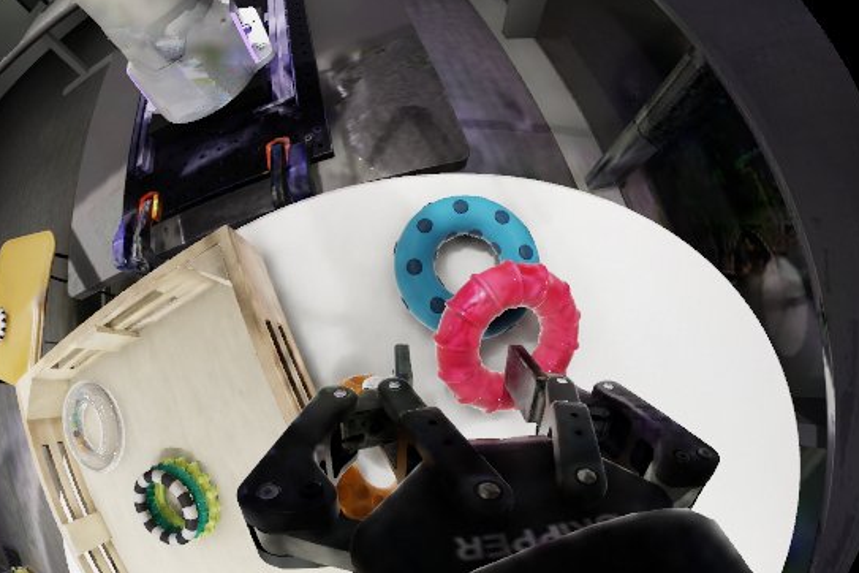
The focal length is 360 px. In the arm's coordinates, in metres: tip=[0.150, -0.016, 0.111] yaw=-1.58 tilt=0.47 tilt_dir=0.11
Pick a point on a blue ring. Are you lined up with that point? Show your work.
Blue ring: at (507, 231)
Where the gripper would land: (453, 358)
Offset right in the picture ≈ 0.039 m
Offset up in the picture ≈ 0.078 m
Picture right, in the arm's axes = (cos(yaw), sin(yaw)) = (cos(-1.58), sin(-1.58)) = (-0.009, -1.000)
Picture up, in the arm's axes = (-sin(yaw), cos(yaw)) = (1.000, -0.009)
Move = offset right × picture right + offset up × picture up = 0.039 × (-0.009, -1.000) + 0.078 × (1.000, -0.009) = (0.078, -0.040) m
Goal = tip + move = (0.150, -0.016) + (0.078, -0.040) = (0.228, -0.056) m
Length of the move = √(0.078² + (-0.040)²) = 0.088 m
Lined up (within 0.02 m)? 0.088 ≥ 0.02, so no
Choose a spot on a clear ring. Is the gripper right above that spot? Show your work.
Clear ring: at (79, 393)
Where the gripper would land: (453, 358)
Offset right in the picture ≈ -0.305 m
Offset up in the picture ≈ -0.040 m
Picture right, in the arm's axes = (cos(yaw), sin(yaw)) = (cos(-1.58), sin(-1.58)) = (-0.009, -1.000)
Picture up, in the arm's axes = (-sin(yaw), cos(yaw)) = (1.000, -0.009)
Move = offset right × picture right + offset up × picture up = -0.305 × (-0.009, -1.000) + (-0.040) × (1.000, -0.009) = (-0.037, 0.305) m
Goal = tip + move = (0.150, -0.016) + (-0.037, 0.305) = (0.113, 0.289) m
Length of the move = √((-0.037)² + 0.305²) = 0.307 m
Lined up (within 0.02 m)? 0.307 ≥ 0.02, so no
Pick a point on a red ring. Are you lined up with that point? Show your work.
Red ring: at (491, 293)
Where the gripper would land: (453, 358)
Offset right in the picture ≈ 0.019 m
Offset up in the picture ≈ 0.032 m
Picture right, in the arm's axes = (cos(yaw), sin(yaw)) = (cos(-1.58), sin(-1.58)) = (-0.009, -1.000)
Picture up, in the arm's axes = (-sin(yaw), cos(yaw)) = (1.000, -0.009)
Move = offset right × picture right + offset up × picture up = 0.019 × (-0.009, -1.000) + 0.032 × (1.000, -0.009) = (0.032, -0.019) m
Goal = tip + move = (0.150, -0.016) + (0.032, -0.019) = (0.182, -0.035) m
Length of the move = √(0.032² + (-0.019)²) = 0.037 m
Lined up (within 0.02 m)? 0.037 ≥ 0.02, so no
